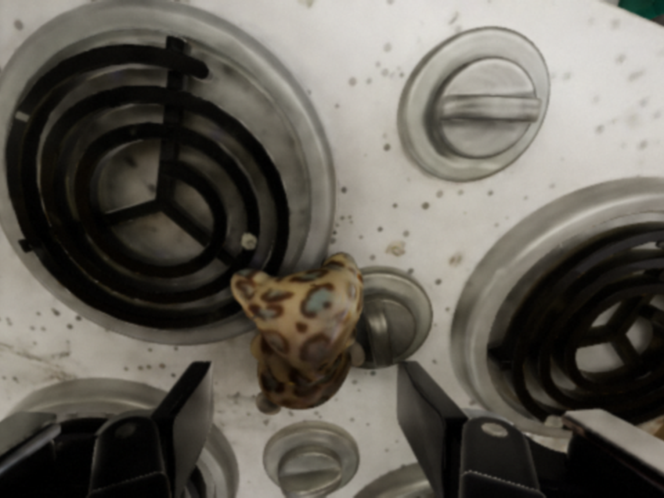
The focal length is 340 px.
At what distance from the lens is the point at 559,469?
2.81 inches

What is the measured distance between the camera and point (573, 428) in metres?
0.074

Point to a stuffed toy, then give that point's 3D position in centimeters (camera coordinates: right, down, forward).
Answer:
(302, 367), at (-1.1, 4.1, 11.8)

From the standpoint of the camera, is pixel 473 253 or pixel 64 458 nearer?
pixel 64 458

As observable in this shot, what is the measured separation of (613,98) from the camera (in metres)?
0.140

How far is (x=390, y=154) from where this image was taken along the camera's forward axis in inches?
5.40

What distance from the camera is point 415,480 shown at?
0.193 m

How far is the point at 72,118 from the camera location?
10.1 centimetres

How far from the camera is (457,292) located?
16.3 centimetres

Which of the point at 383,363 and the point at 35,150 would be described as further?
the point at 383,363

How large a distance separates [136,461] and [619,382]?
200 millimetres

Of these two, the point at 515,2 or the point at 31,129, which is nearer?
the point at 31,129

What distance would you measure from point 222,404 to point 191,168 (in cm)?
12.4

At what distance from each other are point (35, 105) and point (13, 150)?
0.059 ft

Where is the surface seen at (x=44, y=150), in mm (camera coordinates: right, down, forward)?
(-96, -33, 103)

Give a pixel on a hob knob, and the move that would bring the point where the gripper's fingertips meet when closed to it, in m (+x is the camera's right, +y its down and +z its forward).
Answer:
(487, 104), offset (0.059, -0.093, -0.007)

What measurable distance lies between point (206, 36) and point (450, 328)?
0.158 meters

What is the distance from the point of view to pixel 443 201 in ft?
0.481

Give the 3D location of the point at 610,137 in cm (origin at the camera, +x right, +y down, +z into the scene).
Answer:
(10.8, -4.4, 14.5)
